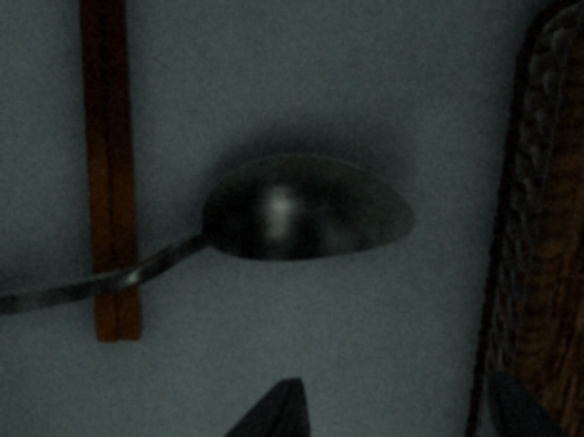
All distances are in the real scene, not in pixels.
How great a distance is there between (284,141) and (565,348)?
127 millimetres

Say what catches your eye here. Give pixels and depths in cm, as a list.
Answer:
- chopstick (118, 90): 20.2 cm
- silver spoon (299, 189): 21.6 cm

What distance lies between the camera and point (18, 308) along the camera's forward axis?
0.226 meters

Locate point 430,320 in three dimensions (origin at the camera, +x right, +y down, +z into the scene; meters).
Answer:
(0.051, 0.037, 0.240)

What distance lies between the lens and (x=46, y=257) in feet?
0.781

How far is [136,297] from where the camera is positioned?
23.6 centimetres

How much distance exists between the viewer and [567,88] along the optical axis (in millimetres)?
147

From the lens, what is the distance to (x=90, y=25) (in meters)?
0.194

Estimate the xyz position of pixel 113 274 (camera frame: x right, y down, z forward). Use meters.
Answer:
(-0.050, 0.017, 0.214)

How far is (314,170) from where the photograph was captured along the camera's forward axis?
205 mm

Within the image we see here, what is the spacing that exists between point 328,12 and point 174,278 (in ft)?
0.336

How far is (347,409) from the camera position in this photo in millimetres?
263

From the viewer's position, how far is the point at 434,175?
0.696 ft
